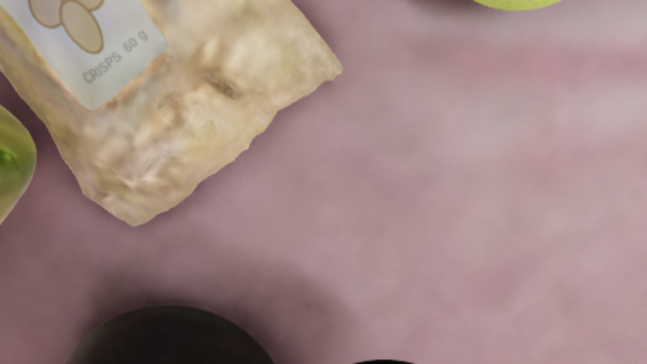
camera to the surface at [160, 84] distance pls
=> It's about 195 mm away.
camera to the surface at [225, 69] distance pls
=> It's about 198 mm away.
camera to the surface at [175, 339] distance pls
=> It's about 212 mm away.
